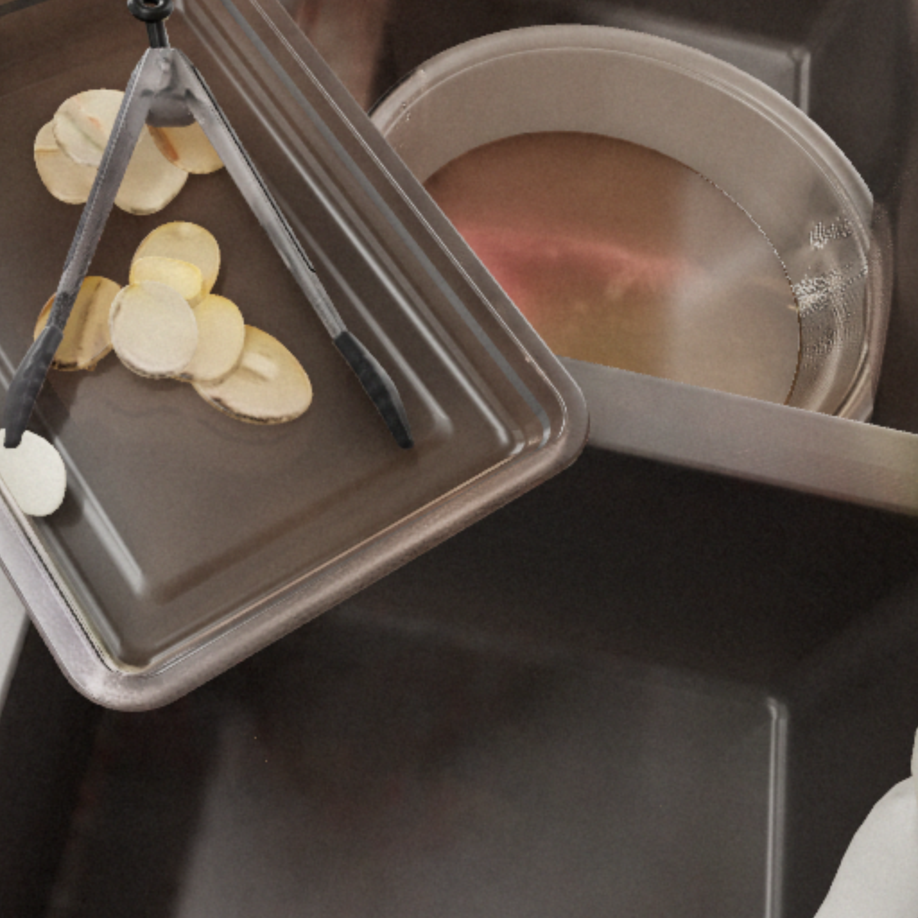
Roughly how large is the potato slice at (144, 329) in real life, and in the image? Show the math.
True span ≈ 3.8 cm
Edge pixels: (109, 329), (196, 329)
Span in the image = 196 - 109 = 87 px
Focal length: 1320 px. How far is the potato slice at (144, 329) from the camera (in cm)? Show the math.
Depth = focal length · true span / span in the image = 1320 · 3.8 / 87 = 57.7 cm
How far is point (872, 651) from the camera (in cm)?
72.1
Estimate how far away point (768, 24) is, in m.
1.071
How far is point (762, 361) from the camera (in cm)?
88.1
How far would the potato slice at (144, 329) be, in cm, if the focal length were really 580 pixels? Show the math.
Depth = focal length · true span / span in the image = 580 · 3.8 / 87 = 25.3 cm
